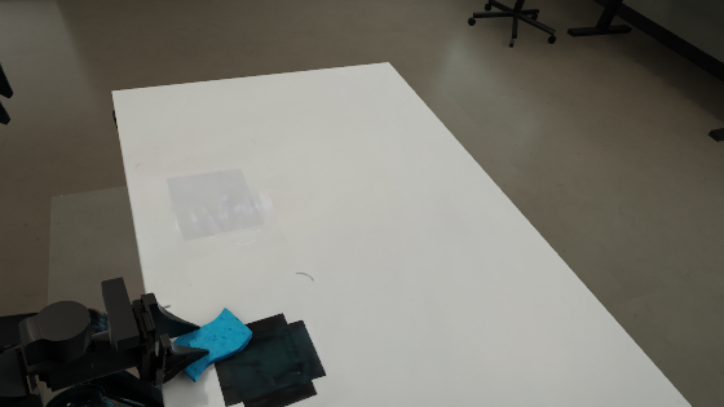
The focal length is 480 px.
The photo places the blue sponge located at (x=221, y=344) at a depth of 74.1 centimeters.
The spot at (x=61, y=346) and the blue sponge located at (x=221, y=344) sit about 24.2 centimeters from each other.
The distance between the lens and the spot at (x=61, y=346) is 54.2 centimeters.
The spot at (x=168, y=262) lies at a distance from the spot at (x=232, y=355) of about 22.0 centimeters.
